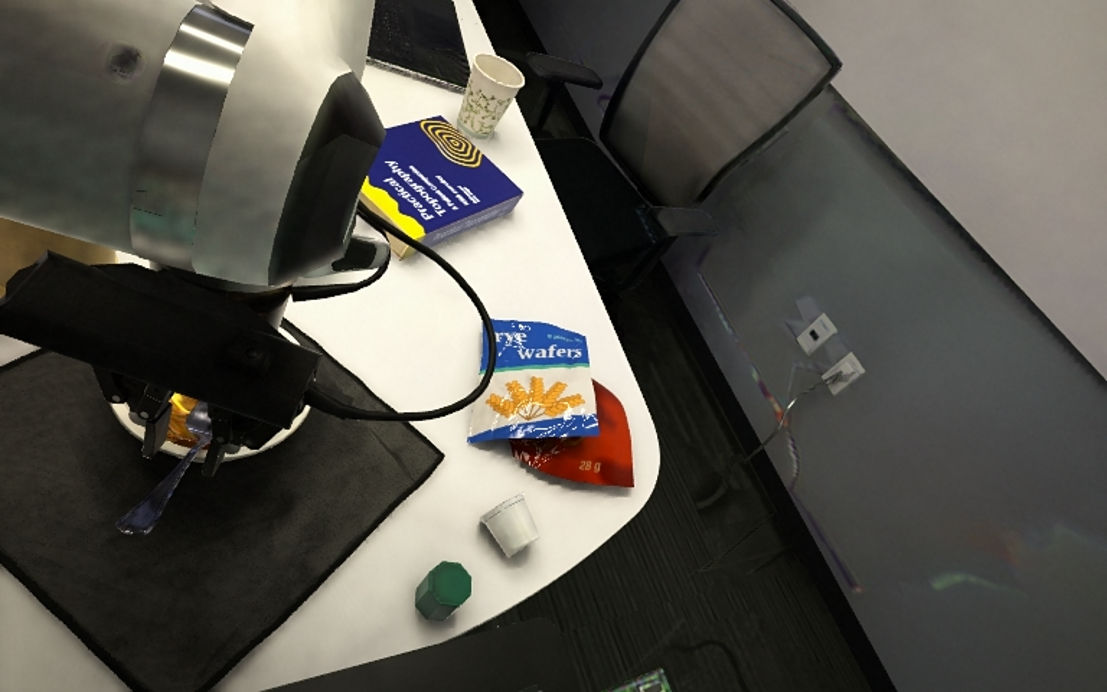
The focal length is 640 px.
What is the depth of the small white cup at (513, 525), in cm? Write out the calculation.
True size ≈ 4.7 cm
Edges: (500, 503), (526, 546)
Size in the image = √((526 − 500)² + (546 − 503)²) = 50 px
Distance = focal length × true size ÷ size in the image = 640 × 4.7 ÷ 50 = 60.2 cm
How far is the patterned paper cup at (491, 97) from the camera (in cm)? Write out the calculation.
True size ≈ 13.4 cm
Edges: (481, 139), (501, 57)
Size in the image = √((501 − 481)² + (139 − 57)²) = 84 px
Distance = focal length × true size ÷ size in the image = 640 × 13.4 ÷ 84 = 102.1 cm
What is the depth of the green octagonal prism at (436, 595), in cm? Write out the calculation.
True size ≈ 5.1 cm
Edges: (420, 612), (463, 569)
Size in the image = √((463 − 420)² + (612 − 569)²) = 61 px
Distance = focal length × true size ÷ size in the image = 640 × 5.1 ÷ 61 = 53.5 cm
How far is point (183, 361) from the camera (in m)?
0.291
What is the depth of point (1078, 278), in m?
1.312
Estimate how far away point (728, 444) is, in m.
2.035
